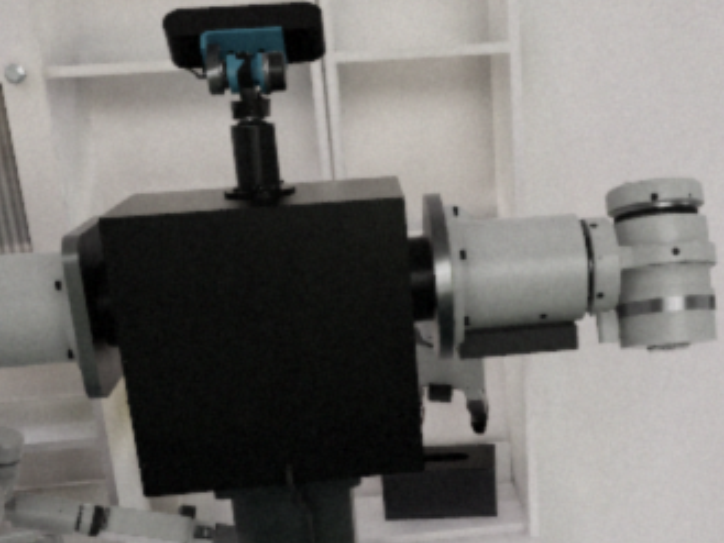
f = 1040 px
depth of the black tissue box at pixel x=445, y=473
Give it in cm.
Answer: about 184.2 cm
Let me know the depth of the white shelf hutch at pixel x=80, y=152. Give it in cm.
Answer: about 178.6 cm
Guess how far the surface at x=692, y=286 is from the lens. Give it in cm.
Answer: about 104.0 cm
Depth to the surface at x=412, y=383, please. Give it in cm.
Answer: about 102.7 cm
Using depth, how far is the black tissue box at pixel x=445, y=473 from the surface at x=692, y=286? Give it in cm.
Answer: about 89.6 cm
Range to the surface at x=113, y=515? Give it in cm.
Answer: about 155.4 cm
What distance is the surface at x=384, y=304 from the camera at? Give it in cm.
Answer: about 101.0 cm
